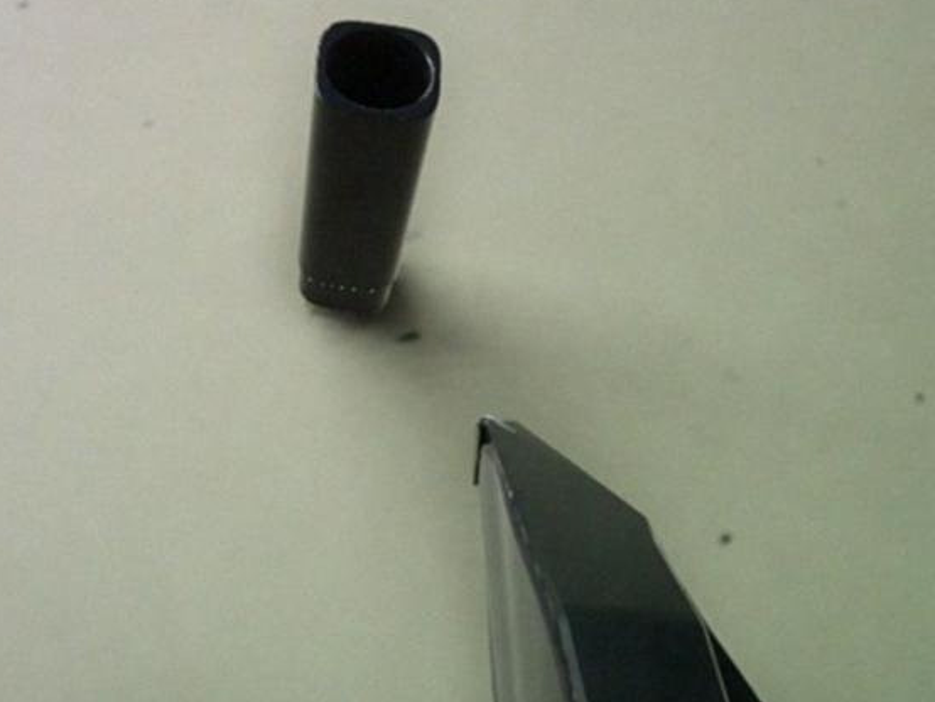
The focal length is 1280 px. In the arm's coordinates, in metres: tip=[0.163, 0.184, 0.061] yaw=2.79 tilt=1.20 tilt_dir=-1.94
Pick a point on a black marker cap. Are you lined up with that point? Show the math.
Black marker cap: pixel (380, 124)
Spot straight below the gripper: (190, 549)
Gap right in the picture ≈ 0.015 m
Gap up in the picture ≈ 0.025 m
Picture right, in the arm's axes = (cos(yaw), sin(yaw)) = (cos(2.79), sin(2.79)) = (-0.939, 0.344)
Picture up, in the arm's axes = (-sin(yaw), cos(yaw)) = (-0.344, -0.939)
Move = gap right * picture right + gap up * picture up = 0.015 * (-0.939, 0.344) + 0.025 * (-0.344, -0.939) = (-0.023, -0.018) m
New position = tip + move = (0.163, 0.184) + (-0.023, -0.018) = (0.140, 0.166) m
Length of the move = sqrt((-0.023)^2 + (-0.018)^2) = 0.029 m
Lined up (within 0.02 m)? 0.029 >= 0.02, so no
